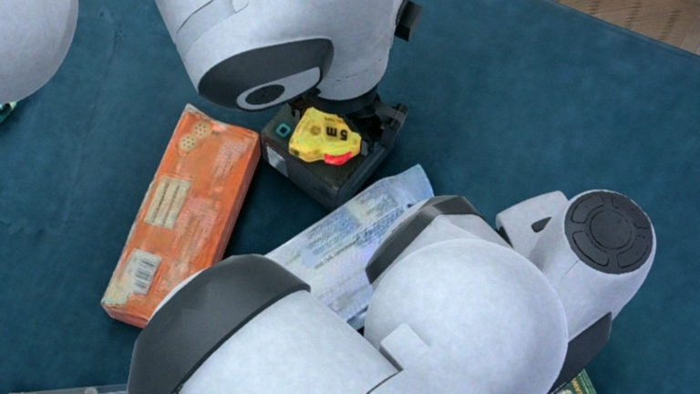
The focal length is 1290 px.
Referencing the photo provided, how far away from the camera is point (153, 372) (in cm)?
61.7

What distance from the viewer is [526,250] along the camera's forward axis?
1.096m

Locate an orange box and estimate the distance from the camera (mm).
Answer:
(184, 225), 1289 mm

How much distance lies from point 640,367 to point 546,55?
0.359 m

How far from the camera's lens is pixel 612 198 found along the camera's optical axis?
97.5 cm

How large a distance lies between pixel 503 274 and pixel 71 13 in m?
0.356

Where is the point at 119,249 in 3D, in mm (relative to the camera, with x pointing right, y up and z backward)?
(-239, -54, -1334)

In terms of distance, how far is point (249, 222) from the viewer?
53.09 inches

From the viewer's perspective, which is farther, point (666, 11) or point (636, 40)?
point (666, 11)

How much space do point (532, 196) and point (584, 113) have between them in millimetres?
115

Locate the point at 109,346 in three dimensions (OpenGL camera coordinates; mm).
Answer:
(-243, -150, -1299)

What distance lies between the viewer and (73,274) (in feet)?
4.342

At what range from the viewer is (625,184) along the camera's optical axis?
4.509 ft

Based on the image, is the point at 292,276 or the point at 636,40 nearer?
the point at 292,276

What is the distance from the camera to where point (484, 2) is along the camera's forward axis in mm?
1446

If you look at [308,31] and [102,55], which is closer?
[308,31]

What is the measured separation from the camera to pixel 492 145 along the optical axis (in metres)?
1.386

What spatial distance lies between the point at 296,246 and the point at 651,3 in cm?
84.0
